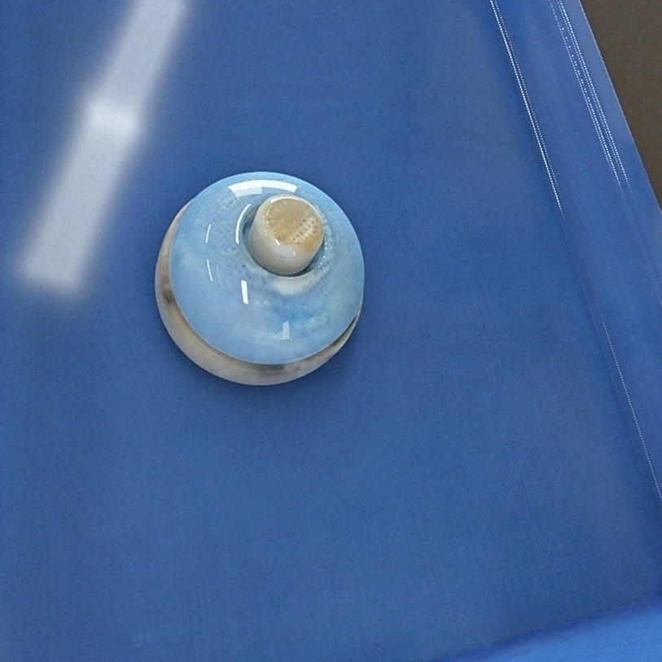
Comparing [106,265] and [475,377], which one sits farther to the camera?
[475,377]

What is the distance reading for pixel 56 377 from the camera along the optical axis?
0.150 m

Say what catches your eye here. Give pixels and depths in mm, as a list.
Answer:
- light blue domed disc [240,284]: 139 mm

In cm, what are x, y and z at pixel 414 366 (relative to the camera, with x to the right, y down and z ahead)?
(2.8, 1.2, 18.8)

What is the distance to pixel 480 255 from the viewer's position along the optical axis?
21.2cm

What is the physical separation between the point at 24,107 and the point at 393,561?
184mm

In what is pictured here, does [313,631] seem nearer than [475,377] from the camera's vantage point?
Yes

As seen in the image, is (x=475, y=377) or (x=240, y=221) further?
(x=475, y=377)

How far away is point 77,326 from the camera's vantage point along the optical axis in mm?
156

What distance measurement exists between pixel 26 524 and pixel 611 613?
7.02 inches

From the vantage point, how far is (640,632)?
178 millimetres

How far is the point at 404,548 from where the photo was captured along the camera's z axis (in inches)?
6.62

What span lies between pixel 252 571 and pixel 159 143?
0.455 ft

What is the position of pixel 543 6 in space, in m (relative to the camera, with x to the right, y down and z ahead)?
(0.096, -0.147, 0.244)

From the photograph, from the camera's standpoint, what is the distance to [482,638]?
16.8cm

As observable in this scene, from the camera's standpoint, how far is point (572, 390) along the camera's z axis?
0.677 feet

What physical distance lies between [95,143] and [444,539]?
0.169 meters

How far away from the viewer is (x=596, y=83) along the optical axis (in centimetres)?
22.9
